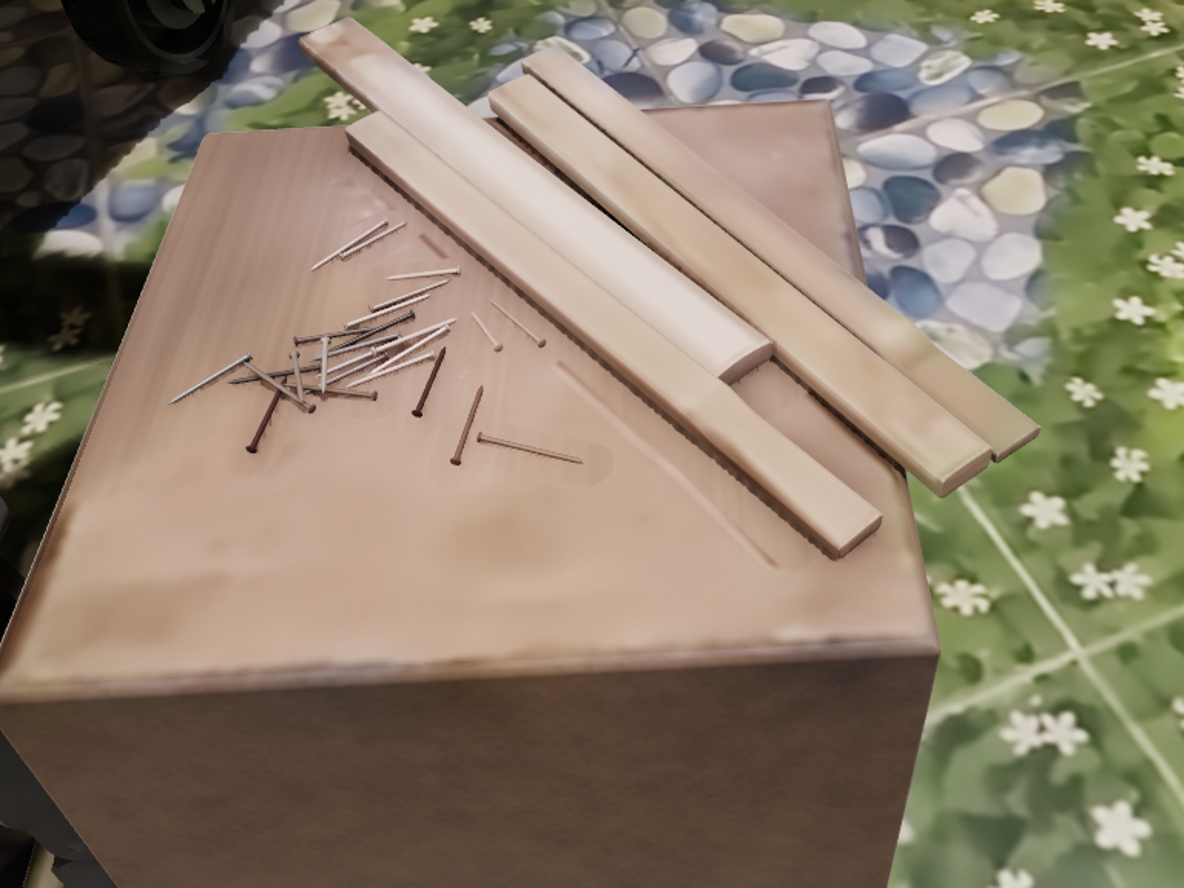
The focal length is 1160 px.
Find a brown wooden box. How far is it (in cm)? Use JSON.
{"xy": [410, 697], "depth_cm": 28.8}
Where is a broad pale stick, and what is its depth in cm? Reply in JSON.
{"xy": [708, 329], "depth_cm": 34.0}
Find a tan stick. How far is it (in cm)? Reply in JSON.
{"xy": [844, 512], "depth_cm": 30.0}
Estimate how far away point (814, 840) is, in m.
0.362
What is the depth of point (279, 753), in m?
0.307
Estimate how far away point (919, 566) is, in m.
0.297
